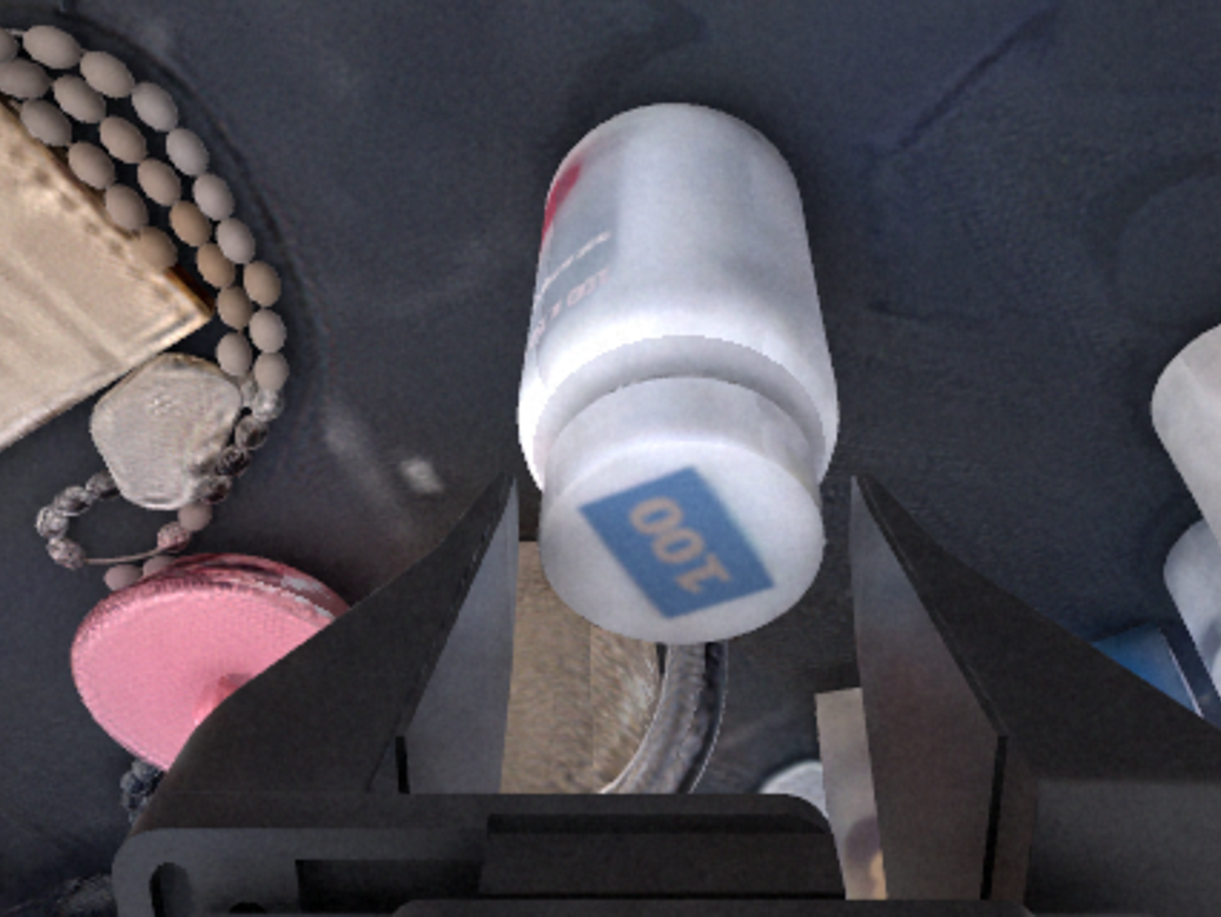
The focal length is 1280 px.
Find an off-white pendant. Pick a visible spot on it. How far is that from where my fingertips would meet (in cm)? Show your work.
Where the fingertips would meet: pixel (684, 510), depth: about 18.7 cm
Off-white pendant: pixel (164, 439), depth: about 27.8 cm
Forward = object depth - fingertip depth = 27.8 - 18.7 = 9.1 cm
Right of the fingertips: about -11.1 cm
Down from the fingertips: about -1.2 cm
Straight-line distance = sqrt(forward^2 + right^2 + down^2) = sqrt(9.1^2 + (-11.1)^2 + (-1.2)^2) = 14.4 cm
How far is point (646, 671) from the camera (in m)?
0.29
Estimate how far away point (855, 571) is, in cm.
18.2
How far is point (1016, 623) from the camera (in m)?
0.14
